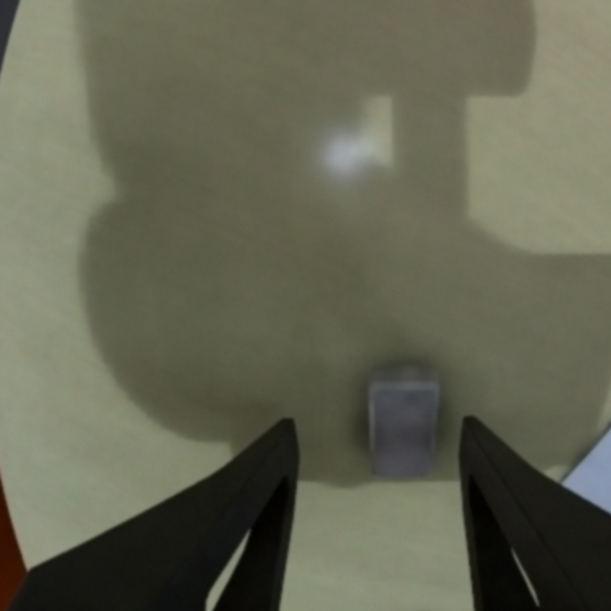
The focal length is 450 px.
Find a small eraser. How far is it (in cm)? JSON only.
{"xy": [416, 417], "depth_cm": 10.5}
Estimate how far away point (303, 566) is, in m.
0.155
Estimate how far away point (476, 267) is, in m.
0.100
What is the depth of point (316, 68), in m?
0.084
